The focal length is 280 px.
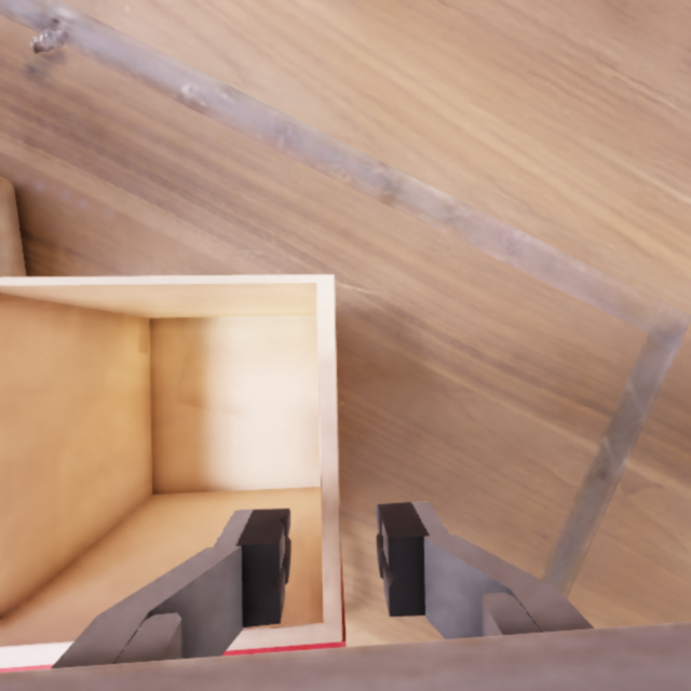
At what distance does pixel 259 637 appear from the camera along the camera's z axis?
0.085m

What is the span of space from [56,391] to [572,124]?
31.4 centimetres

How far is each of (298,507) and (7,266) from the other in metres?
0.207

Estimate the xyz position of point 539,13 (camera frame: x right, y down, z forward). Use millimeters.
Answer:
(125, -215, 183)

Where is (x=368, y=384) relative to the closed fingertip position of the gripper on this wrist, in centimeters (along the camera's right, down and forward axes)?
(1.8, -2.8, 9.3)

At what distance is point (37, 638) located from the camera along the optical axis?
83mm

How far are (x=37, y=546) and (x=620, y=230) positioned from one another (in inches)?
13.20

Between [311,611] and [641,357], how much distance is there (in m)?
0.238

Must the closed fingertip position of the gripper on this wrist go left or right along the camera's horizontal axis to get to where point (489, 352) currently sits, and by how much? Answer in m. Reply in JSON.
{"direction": "right", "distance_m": 0.095}

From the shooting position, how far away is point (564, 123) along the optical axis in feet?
0.601

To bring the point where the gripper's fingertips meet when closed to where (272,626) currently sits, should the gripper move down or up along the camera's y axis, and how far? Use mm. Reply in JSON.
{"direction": "down", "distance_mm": 32}

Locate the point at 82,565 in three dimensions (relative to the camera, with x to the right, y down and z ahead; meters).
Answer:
(-0.104, 0.087, 0.112)

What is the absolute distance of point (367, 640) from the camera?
0.174 m

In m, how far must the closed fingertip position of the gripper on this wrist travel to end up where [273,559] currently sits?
0.024

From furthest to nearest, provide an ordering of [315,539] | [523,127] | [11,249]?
[523,127], [11,249], [315,539]

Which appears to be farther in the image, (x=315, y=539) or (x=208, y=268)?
(x=208, y=268)

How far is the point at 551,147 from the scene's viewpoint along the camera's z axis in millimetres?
183

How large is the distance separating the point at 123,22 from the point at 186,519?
287 mm

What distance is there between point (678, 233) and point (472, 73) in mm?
171

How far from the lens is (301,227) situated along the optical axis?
0.571ft

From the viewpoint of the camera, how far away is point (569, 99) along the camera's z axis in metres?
0.184

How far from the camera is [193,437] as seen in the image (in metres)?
0.167

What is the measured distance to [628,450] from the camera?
183 mm

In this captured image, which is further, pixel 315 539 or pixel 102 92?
pixel 102 92

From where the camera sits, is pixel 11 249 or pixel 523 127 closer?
pixel 11 249

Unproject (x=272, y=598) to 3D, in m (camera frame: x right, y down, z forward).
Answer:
(-0.016, 0.056, 0.062)

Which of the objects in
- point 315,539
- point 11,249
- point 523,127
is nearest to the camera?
point 315,539
